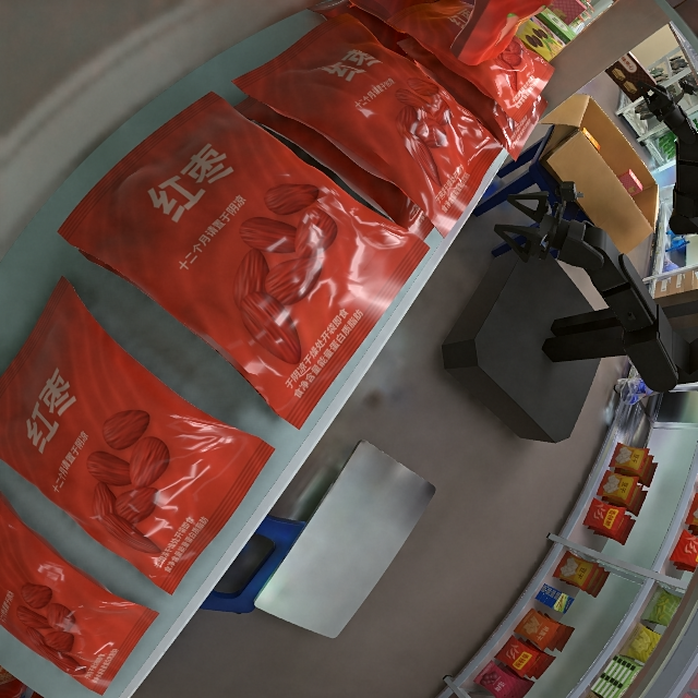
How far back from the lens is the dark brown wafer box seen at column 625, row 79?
Looks like 49.4 cm.
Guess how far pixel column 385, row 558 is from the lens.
104.5 cm.
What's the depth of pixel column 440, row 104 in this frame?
Close to 22.8 cm.
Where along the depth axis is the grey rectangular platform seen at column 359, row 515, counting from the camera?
Around 103.7 cm.
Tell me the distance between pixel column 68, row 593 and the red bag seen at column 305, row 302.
About 26.3 cm apart.
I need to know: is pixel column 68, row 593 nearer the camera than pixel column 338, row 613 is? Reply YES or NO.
YES
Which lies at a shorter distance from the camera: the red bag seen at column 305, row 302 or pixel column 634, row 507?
the red bag seen at column 305, row 302
